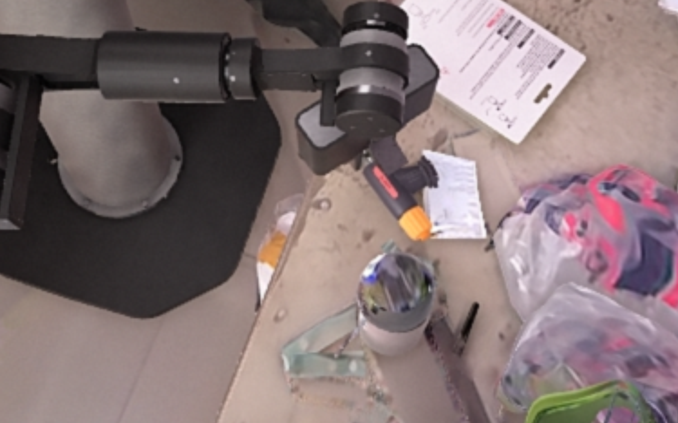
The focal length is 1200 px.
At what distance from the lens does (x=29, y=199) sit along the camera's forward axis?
2.100 m

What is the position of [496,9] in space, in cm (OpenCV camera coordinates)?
(17.8, -22.8, 134.9)

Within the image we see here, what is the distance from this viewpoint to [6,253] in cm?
206.7

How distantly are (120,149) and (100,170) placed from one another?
0.079 meters

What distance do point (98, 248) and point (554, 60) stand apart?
1014 mm

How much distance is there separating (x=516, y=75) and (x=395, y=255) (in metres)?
0.319

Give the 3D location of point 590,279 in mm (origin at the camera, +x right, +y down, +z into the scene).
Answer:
(259, 70, 1237)

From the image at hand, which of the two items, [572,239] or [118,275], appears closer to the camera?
[572,239]

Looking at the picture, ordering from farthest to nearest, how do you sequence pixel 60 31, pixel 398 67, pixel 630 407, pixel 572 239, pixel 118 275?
1. pixel 118 275
2. pixel 60 31
3. pixel 572 239
4. pixel 630 407
5. pixel 398 67

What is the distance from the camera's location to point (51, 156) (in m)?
2.113

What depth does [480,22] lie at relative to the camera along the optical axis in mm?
1343

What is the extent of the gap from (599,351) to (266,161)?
107.8cm

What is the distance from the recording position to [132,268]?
206.2 cm

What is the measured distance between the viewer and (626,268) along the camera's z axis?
4.057ft

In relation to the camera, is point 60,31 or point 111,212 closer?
point 60,31

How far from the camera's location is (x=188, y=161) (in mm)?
2127

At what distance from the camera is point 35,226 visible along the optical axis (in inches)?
82.03
